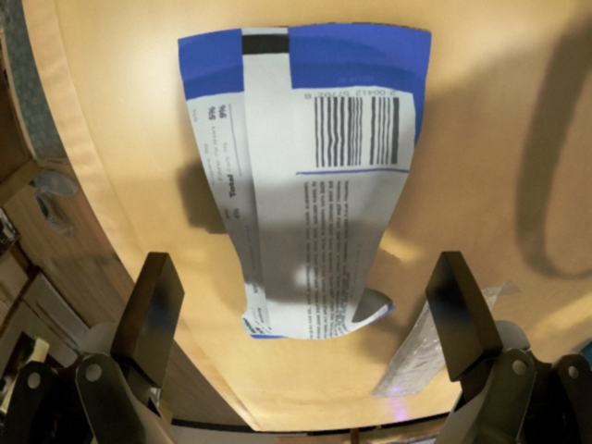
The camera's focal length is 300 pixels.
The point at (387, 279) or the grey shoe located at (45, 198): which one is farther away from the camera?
That's the grey shoe located at (45, 198).

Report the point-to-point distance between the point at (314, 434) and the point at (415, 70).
About 0.608 m, straight-line.

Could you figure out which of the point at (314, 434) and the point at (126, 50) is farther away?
The point at (314, 434) is deeper.

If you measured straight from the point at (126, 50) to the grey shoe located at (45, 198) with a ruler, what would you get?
Around 1.333 m.

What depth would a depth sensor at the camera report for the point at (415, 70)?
I'd estimate 0.076 m.

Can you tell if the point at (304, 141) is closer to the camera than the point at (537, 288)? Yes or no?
yes

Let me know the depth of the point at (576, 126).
I'd say 0.085 m.

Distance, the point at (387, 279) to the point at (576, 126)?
My estimate is 0.116 m.

